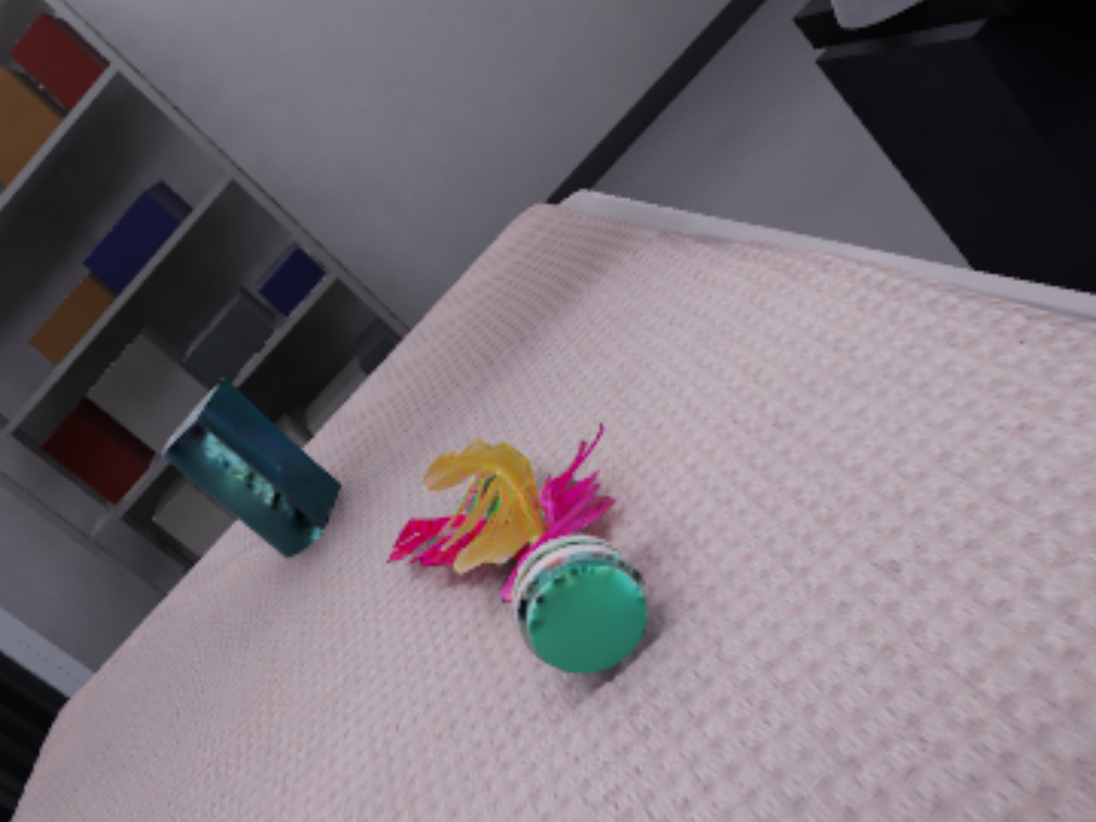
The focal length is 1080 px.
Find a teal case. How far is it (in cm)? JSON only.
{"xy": [242, 473], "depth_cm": 66.2}
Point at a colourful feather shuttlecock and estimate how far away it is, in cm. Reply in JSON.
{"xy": [567, 589], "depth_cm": 31.8}
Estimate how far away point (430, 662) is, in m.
0.44
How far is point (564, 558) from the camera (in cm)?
32.1
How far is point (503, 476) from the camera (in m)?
0.44
